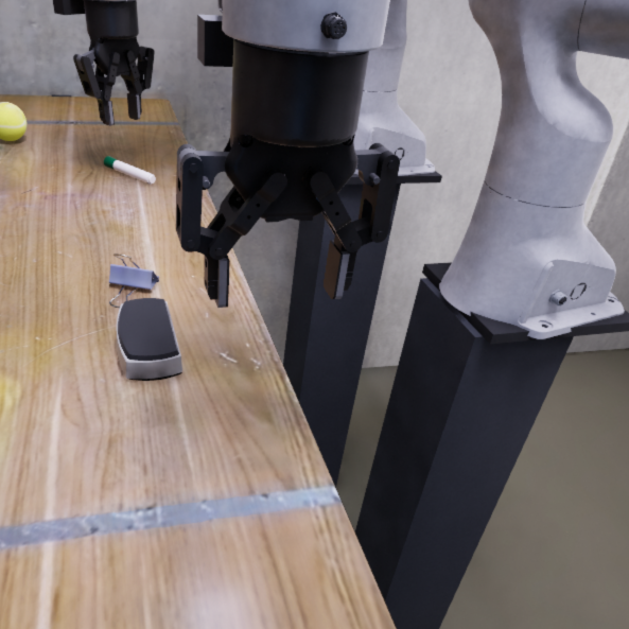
How far does the grey paper clamp located at (138, 280) lie from the point of view of this shot? (in m) Round it. Digits only.
0.69
Could you check which is nearer to the camera, the yellow tennis ball located at (0, 116) or the whiteboard eraser located at (143, 327)?
whiteboard eraser
is the whiteboard eraser located at (143, 327) thinner than 0.024 m across
Return a boolean.
False
